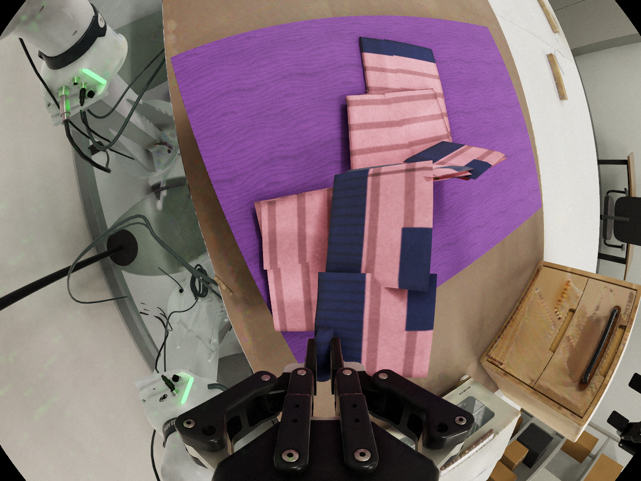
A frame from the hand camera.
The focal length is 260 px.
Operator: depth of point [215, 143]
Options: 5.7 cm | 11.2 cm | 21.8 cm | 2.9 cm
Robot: 21.8 cm
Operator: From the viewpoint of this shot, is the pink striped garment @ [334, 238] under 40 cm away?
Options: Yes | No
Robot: Yes
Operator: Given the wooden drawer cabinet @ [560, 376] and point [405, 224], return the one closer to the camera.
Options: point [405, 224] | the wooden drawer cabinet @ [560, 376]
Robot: point [405, 224]
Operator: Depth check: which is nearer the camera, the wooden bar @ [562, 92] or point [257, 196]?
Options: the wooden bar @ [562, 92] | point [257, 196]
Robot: point [257, 196]
